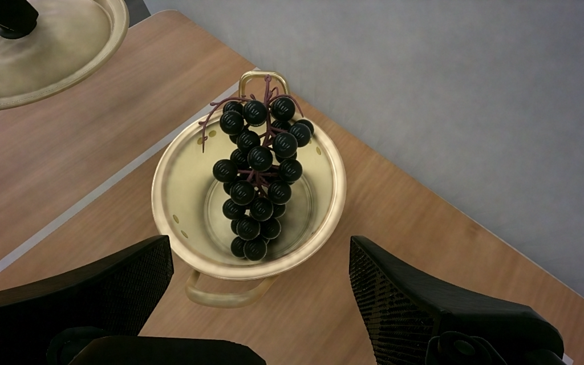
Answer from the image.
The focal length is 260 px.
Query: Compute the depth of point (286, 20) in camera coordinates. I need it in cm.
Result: 26.8 cm
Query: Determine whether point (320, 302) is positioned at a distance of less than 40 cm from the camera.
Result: Yes
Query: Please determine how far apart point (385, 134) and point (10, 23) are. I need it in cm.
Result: 33.0 cm
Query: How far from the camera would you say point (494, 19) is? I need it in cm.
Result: 15.0 cm
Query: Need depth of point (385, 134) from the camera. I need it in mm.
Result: 280 mm
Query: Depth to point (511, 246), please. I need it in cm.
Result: 26.3 cm
